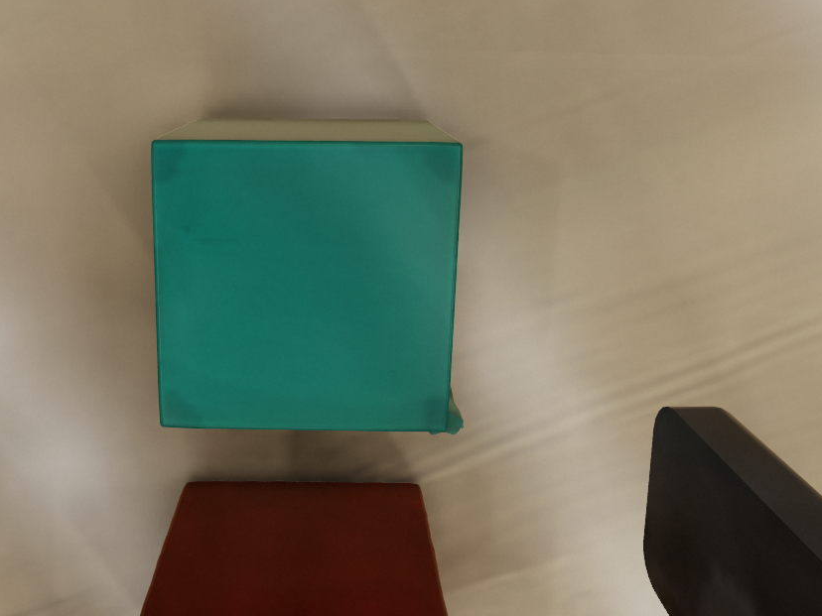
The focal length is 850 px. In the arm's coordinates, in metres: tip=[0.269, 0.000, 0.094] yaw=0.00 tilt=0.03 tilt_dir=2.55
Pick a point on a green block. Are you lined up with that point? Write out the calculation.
Green block: pixel (330, 307)
Where the gripper would land: (279, 374)
Error right in the image ≈ 0.007 m
Error up in the image ≈ 0.011 m
Image right, in the arm's axes = (cos(yaw), sin(yaw)) = (cos(0.00), sin(0.00)) = (1.000, 0.000)
Image up, in the arm's axes = (-sin(yaw), cos(yaw)) = (0.000, 1.000)
Move = error right × image right + error up × image up = 0.007 × (1.000, 0.000) + 0.011 × (0.000, 1.000) = (0.007, 0.011) m
New position = tip + move = (0.269, 0.000) + (0.007, 0.011) = (0.276, 0.011) m
Length of the move = √(0.007² + 0.011²) = 0.013 m
Lined up (within 0.02 m)? 0.013 < 0.02, so yes
